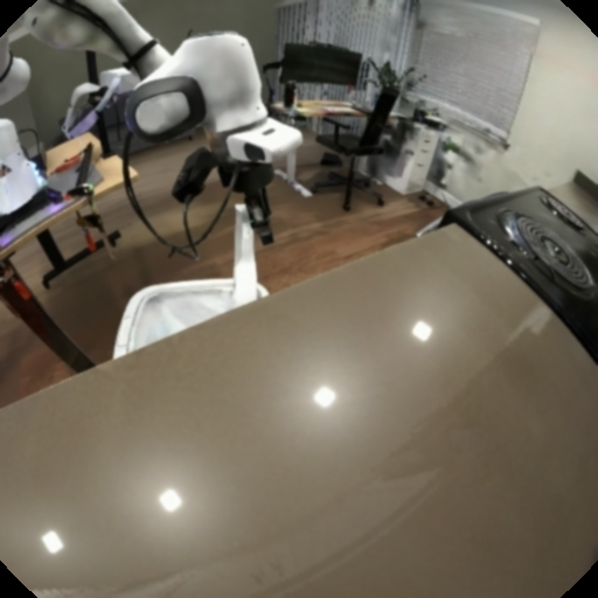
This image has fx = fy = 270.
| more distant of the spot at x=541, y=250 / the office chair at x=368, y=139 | The office chair at x=368, y=139. |
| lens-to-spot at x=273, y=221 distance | 74 in. |
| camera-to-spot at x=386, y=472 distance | 5 in. |
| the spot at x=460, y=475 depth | 5 in. |
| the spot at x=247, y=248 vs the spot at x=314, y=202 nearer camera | The spot at x=247, y=248. |
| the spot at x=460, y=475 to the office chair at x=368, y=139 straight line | 81 in. |
